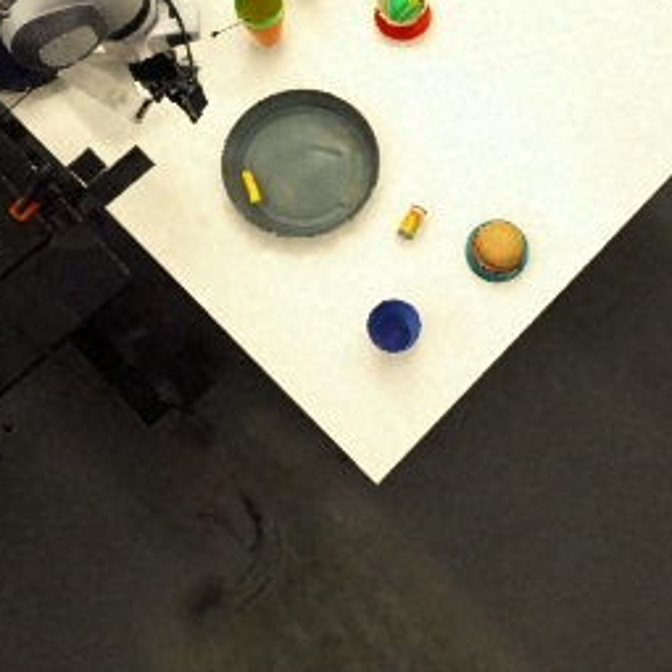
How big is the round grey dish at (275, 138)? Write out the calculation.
Actual size ≈ 24.9 cm
Edges: (222, 164), (379, 164)
Size in pixels = 379 - 222 = 157 px
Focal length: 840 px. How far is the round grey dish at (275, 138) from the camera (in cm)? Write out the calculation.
Depth = focal length · actual size / size in pixels = 840 · 24.9 / 157 = 133.2 cm
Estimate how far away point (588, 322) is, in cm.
202.0
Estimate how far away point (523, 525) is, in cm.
190.3
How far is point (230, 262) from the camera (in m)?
1.31
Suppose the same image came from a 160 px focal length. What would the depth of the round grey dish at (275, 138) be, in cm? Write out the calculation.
Depth = focal length · actual size / size in pixels = 160 · 24.9 / 157 = 25.4 cm
